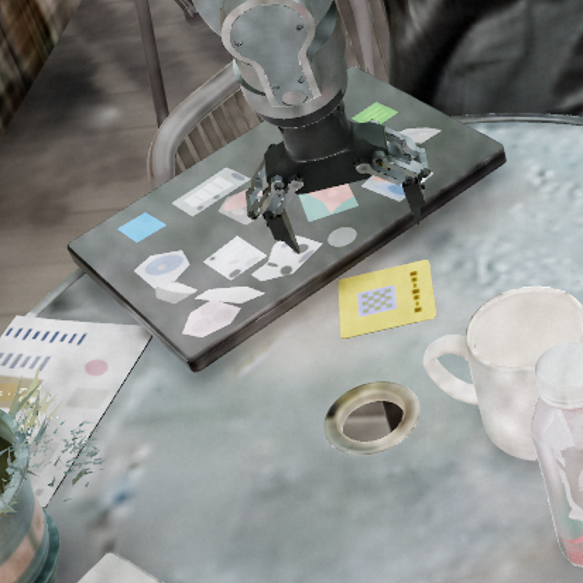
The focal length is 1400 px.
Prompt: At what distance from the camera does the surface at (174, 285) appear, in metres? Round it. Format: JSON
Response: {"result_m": 1.2}

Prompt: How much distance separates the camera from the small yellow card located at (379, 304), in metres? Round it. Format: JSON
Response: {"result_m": 1.2}

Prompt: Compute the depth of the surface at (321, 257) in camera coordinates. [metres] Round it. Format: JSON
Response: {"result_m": 1.2}

